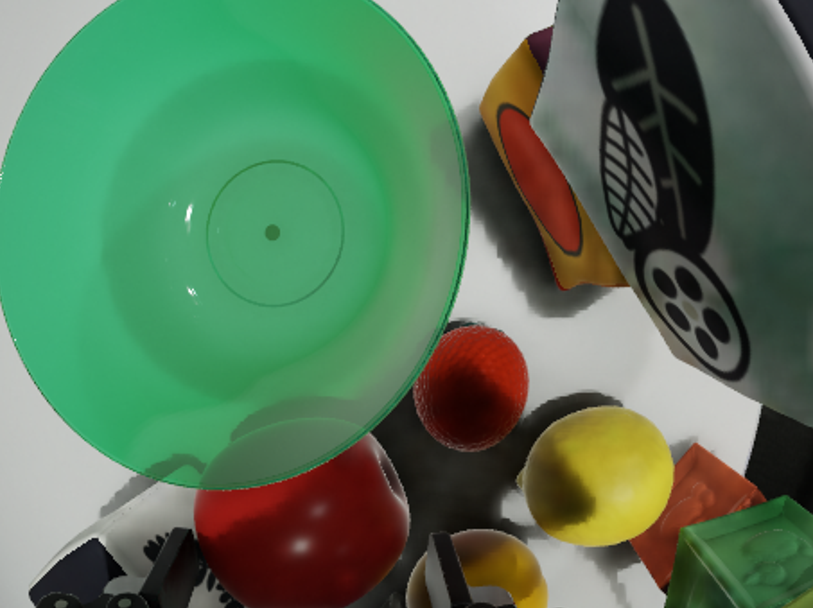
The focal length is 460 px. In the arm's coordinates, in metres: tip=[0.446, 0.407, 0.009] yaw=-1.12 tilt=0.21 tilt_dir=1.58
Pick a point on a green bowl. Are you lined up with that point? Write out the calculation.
Green bowl: pixel (264, 334)
Spot straight below the gripper: (335, 485)
Error right in the image ≈ -0.028 m
Error up in the image ≈ 0.069 m
Image right, in the arm's axes = (cos(yaw), sin(yaw)) = (cos(-1.12), sin(-1.12)) = (0.436, -0.900)
Image up, in the arm's axes = (-sin(yaw), cos(yaw)) = (0.900, 0.436)
Move = error right · image right + error up · image up = -0.028 · (0.436, -0.900) + 0.069 · (0.900, 0.436) = (0.050, 0.055) m
Goal = tip + move = (0.446, 0.407) + (0.050, 0.055) = (0.496, 0.462) m
Length of the move = √(0.050² + 0.055²) = 0.074 m
Lined up (within 0.02 m)? 0.074 ≥ 0.02, so no
